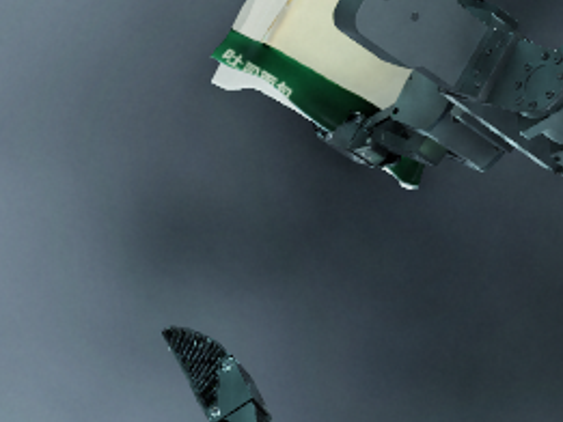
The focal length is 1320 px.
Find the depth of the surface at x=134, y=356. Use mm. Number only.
911
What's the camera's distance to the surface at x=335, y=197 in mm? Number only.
907
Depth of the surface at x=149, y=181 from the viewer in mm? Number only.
916
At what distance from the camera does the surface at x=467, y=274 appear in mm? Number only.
899
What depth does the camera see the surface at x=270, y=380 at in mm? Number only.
905
